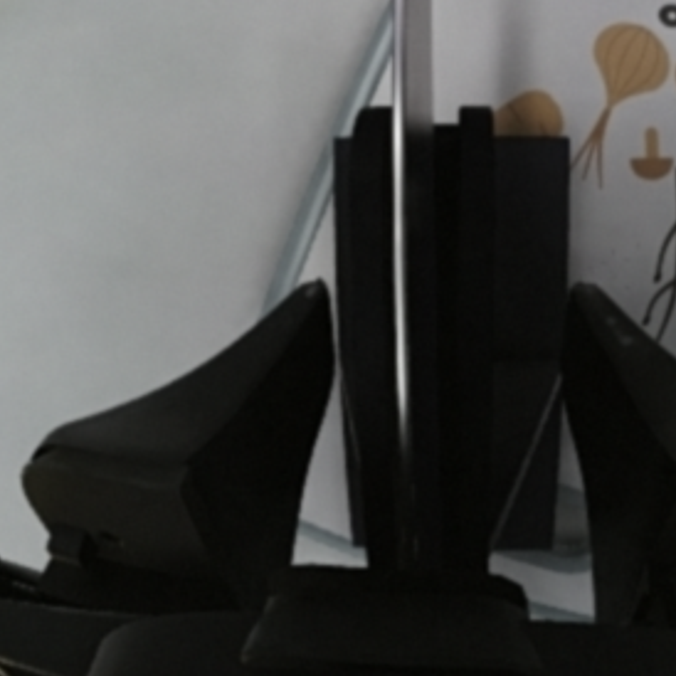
For this image, determine the depth of the knife at <405, 70>. (Unit: metres) Roughly is fine. -> 0.07
Estimate the distance from the camera to the surface at <297, 339>. (Unit: metres) Roughly is fine. -> 0.11
What's the z-distance of the surface at <546, 551> from the camera, in metres? Roughly is fine. -> 0.23
Guess how far the surface at <541, 504> is from the lens. (Unit: metres) Roughly is fine. -> 0.22
Taking 0.2 m as the threshold, is the surface at <294, 294> beyond it from the camera? -> No
